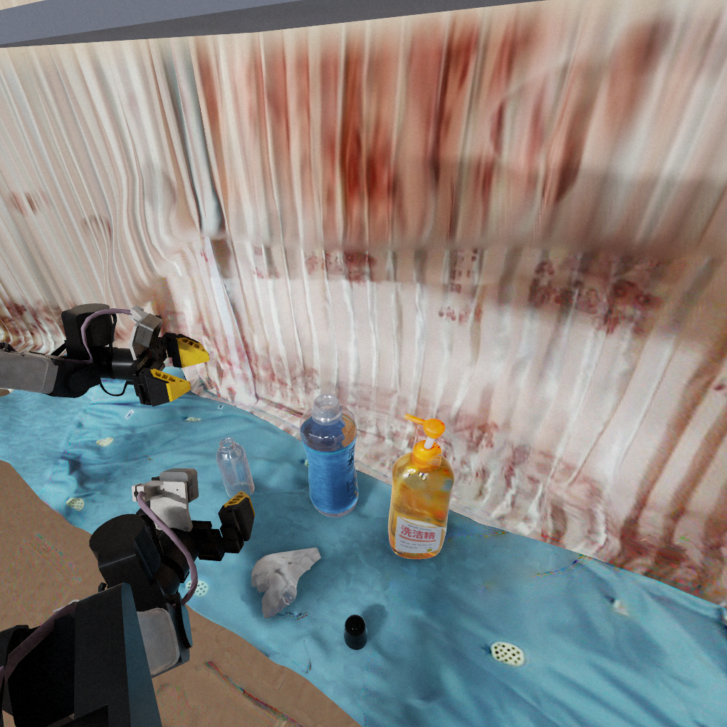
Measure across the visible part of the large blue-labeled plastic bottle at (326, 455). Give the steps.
True size ≈ 7.3 cm
Endpoints: (306, 456), (353, 455)
Size in the image = sqrt((353 - 306)^2 + (456 - 455)^2) = 47 px
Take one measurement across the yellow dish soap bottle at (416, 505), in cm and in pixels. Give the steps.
True size ≈ 8.3 cm
Endpoints: (390, 503), (449, 508)
Size in the image = sqrt((449 - 390)^2 + (508 - 503)^2) = 59 px
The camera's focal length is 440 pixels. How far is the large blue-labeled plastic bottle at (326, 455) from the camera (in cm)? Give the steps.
Depth = focal length * true size / size in the image = 440 * 7.3 / 47 = 68.3 cm
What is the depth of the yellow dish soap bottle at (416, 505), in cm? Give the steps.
Depth = focal length * true size / size in the image = 440 * 8.3 / 59 = 61.9 cm
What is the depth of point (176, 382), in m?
0.709
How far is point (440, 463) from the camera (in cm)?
56.6
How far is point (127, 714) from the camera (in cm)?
21.4
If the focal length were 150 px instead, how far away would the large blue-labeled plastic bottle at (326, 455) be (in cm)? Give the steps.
Depth = focal length * true size / size in the image = 150 * 7.3 / 47 = 23.3 cm
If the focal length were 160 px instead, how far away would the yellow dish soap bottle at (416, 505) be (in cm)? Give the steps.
Depth = focal length * true size / size in the image = 160 * 8.3 / 59 = 22.5 cm
